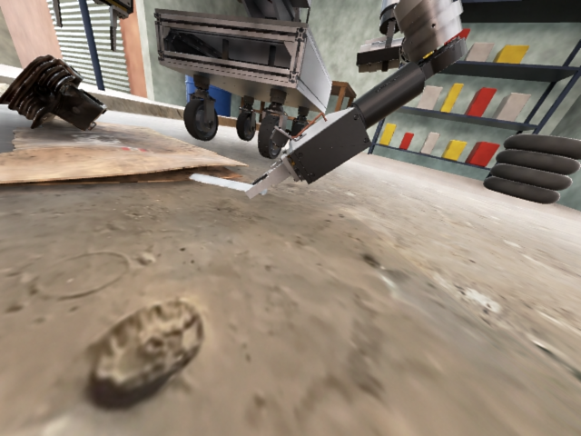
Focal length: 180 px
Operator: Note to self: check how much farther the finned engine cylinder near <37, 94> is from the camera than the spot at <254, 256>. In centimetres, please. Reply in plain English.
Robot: Around 23.9 centimeters, I think.
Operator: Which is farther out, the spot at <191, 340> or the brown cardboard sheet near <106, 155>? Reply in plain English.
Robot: That would be the brown cardboard sheet near <106, 155>.
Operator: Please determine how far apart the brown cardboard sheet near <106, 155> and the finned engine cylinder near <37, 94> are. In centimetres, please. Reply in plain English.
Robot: Just about 32.0 centimeters.
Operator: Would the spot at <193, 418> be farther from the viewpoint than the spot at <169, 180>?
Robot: No.
